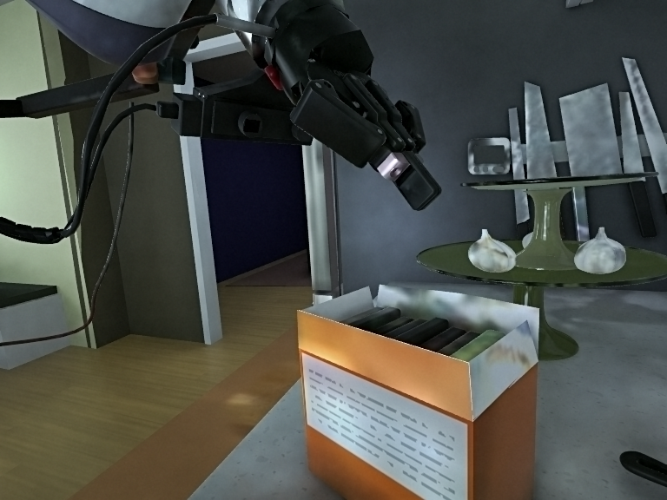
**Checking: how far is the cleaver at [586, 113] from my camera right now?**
The camera is 0.654 m from the cleaver at [586, 113].

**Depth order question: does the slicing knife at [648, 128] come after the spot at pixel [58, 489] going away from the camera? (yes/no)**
no

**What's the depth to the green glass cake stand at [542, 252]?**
Roughly 0.457 m from the viewpoint.

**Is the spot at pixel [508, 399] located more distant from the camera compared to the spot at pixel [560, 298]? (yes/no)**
no

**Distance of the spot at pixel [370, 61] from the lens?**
The spot at pixel [370, 61] sits about 0.299 m away.

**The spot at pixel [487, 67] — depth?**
The spot at pixel [487, 67] sits about 0.710 m away.

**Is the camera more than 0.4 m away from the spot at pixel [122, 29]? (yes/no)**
no

